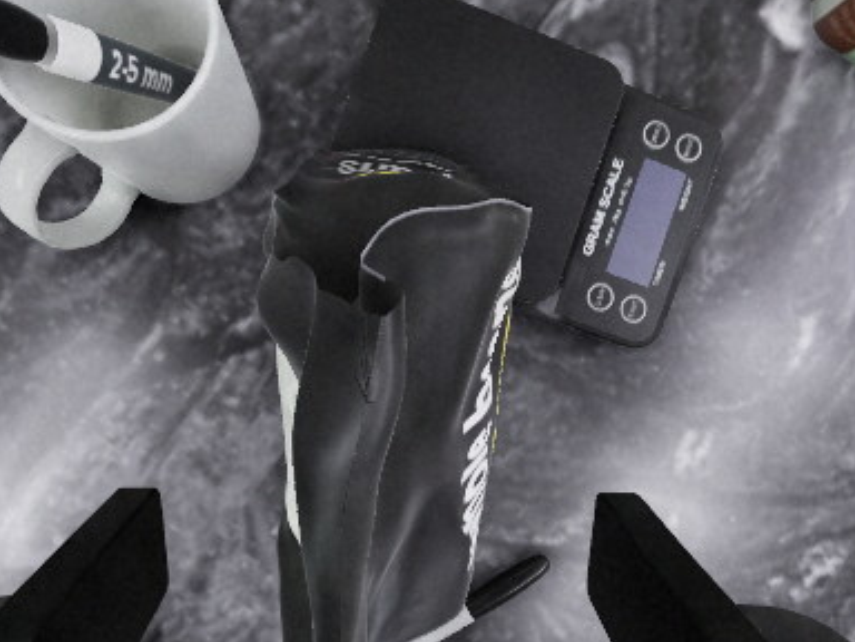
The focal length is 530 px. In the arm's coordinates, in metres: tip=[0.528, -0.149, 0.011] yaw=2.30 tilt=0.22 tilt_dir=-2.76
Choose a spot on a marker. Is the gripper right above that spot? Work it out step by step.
Marker: at (101, 67)
Going straight down, the gripper lands at: (378, 506)
Error right in the image ≈ -0.098 m
Error up in the image ≈ 0.133 m
Image right, in the arm's axes = (cos(yaw), sin(yaw)) = (cos(2.30), sin(2.30)) = (-0.666, 0.746)
Image up, in the arm's axes = (-sin(yaw), cos(yaw)) = (-0.746, -0.666)
Move = error right × image right + error up × image up = -0.098 × (-0.666, 0.746) + 0.133 × (-0.746, -0.666) = (-0.034, -0.162) m
Goal = tip + move = (0.528, -0.149) + (-0.034, -0.162) = (0.494, -0.311) m
Distance to move = √((-0.034)² + (-0.162)²) = 0.166 m
Lined up (within 0.02 m)? 0.166 ≥ 0.02, so no
